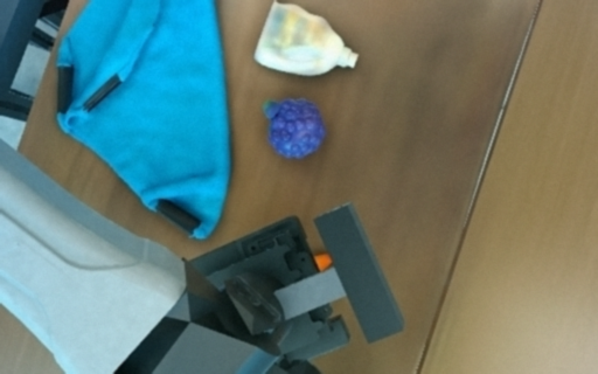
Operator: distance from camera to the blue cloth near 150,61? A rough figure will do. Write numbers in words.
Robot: Sixty-six centimetres
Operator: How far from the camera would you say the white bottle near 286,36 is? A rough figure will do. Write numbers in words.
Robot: Sixty-four centimetres
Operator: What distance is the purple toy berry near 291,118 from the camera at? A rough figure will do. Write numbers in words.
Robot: Sixty-two centimetres
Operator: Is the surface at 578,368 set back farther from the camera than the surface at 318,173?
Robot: No
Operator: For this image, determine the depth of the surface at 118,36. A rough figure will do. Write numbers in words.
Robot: Sixty-five centimetres
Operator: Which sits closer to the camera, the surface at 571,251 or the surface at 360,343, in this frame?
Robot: The surface at 571,251
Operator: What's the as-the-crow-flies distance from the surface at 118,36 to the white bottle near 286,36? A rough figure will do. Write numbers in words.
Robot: Sixteen centimetres
